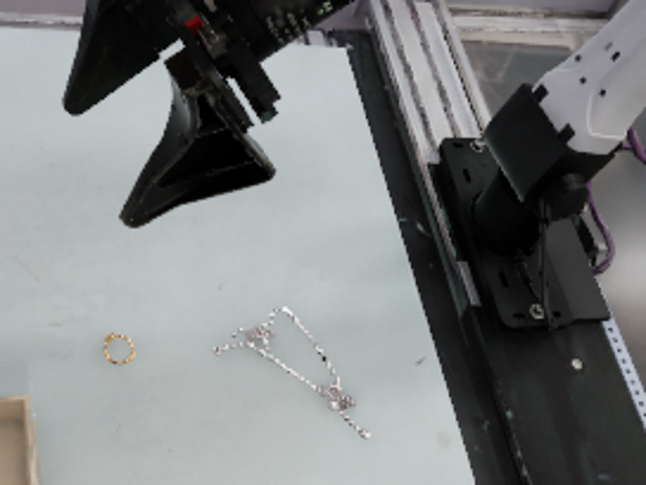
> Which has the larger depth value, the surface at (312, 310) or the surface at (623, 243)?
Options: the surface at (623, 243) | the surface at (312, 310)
the surface at (623, 243)
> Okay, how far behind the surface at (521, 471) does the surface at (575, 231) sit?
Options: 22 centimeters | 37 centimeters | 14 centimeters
14 centimeters
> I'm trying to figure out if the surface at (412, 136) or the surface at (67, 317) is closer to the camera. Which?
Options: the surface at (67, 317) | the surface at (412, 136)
the surface at (67, 317)
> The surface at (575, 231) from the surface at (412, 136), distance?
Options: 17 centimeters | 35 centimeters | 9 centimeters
17 centimeters
